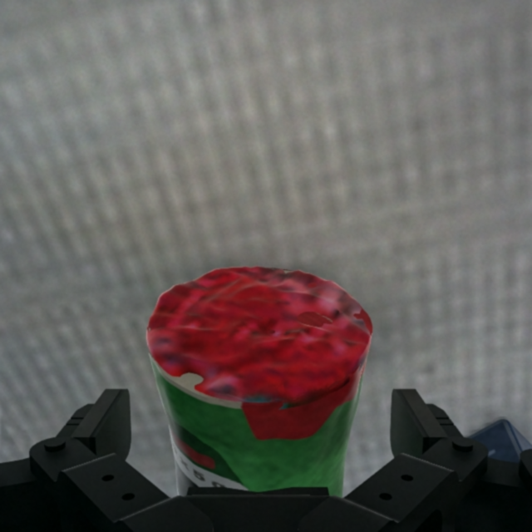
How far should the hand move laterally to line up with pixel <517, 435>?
right: 11 centimeters

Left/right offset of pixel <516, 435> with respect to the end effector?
right: 11 centimeters

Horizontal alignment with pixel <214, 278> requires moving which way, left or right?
left

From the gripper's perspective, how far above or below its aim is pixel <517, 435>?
down: 3 centimeters

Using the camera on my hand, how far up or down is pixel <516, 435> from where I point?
down: 3 centimeters

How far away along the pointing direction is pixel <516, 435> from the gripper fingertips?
roughly 5 centimeters

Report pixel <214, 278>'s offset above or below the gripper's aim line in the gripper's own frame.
up: 4 centimeters

